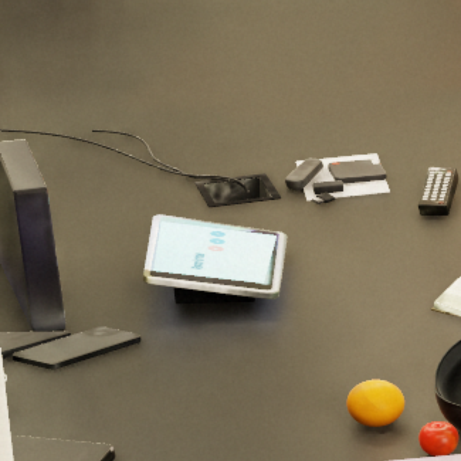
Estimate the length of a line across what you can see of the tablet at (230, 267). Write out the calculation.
Physical span ≈ 20.3 cm
Edges: (146, 255), (282, 275)
Span in the image = √((282 - 146)² + (275 - 255)²) = 137 px
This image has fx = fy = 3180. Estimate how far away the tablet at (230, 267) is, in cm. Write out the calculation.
Distance = focal length × physical span / span in the image = 3180 × 20.3 / 137 = 471.2 cm
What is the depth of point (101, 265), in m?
4.86
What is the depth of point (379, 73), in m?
5.67
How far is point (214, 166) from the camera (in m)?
5.25
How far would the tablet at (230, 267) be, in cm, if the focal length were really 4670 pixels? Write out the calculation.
Distance = focal length × physical span / span in the image = 4670 × 20.3 / 137 = 692.0 cm
